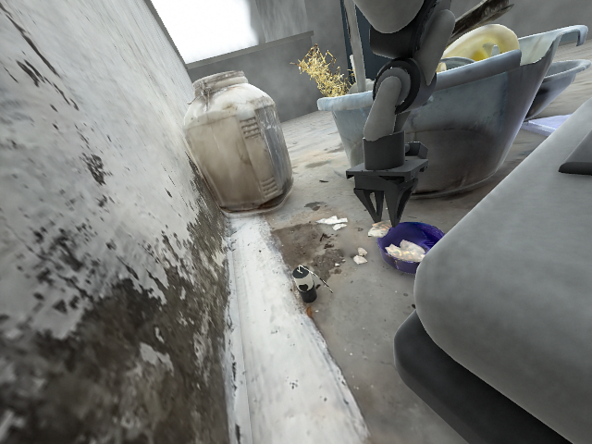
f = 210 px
the black white capacitor at (299, 277) to the long white shard at (376, 230) dist: 137 mm
viewer distance to the black white capacitor at (299, 277): 321 mm
sensor-to-long white shard at (376, 230) distance: 322 mm
the long grey strip at (351, 5) distance from viewpoint: 351 mm
the surface at (525, 401) range from camera: 99 mm
measured depth of the large square jar at (227, 155): 577 mm
